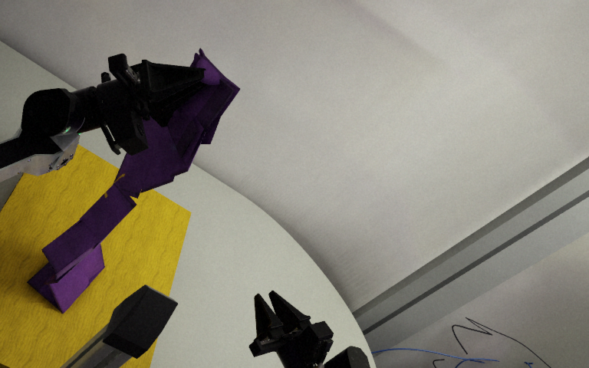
depth reading for the trousers @ (159,163) (m): 0.95
camera range to the point at (448,121) (m): 1.61
foreground pick, the point at (1,226) vs the point at (278,195): point at (1,226)
the point at (84,8) / the trousers @ (159,163) distance (m): 0.71
distance camera to the point at (512,60) (m): 1.49
the point at (512,60) to the point at (448,121) straight line (m): 0.22
more distant of the point at (99,296) / the point at (84,8): point at (84,8)
